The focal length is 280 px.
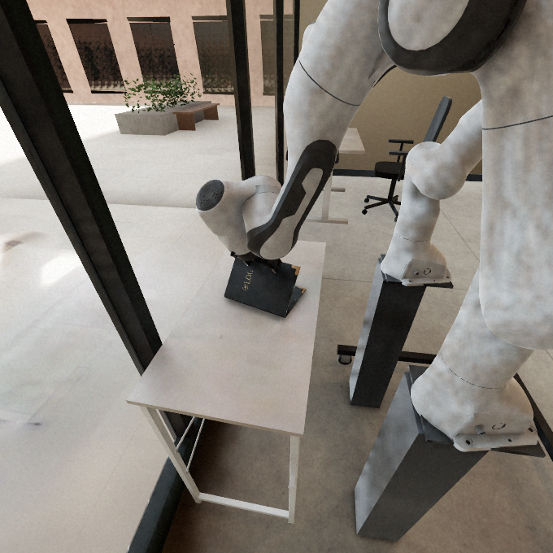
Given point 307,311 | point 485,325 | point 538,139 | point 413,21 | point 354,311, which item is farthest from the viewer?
point 354,311

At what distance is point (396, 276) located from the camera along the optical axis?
3.003 ft

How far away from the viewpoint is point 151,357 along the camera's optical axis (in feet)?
2.75

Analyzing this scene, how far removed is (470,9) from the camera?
0.774 ft

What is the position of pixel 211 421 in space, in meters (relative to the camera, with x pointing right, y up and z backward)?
(-0.308, -0.689, -1.324)

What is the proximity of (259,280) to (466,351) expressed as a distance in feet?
1.83

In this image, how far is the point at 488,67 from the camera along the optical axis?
28.5cm

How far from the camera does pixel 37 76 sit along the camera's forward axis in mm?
460

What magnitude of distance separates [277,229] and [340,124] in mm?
190

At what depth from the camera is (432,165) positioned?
2.247ft

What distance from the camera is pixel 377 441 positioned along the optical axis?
31.81 inches

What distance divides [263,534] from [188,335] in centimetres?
81.1

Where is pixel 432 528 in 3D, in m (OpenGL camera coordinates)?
(0.568, -0.917, -0.976)

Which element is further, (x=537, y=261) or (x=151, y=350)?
(x=151, y=350)

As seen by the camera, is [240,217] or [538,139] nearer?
[538,139]

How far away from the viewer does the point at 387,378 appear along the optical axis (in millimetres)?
1210

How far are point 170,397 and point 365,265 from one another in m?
2.04
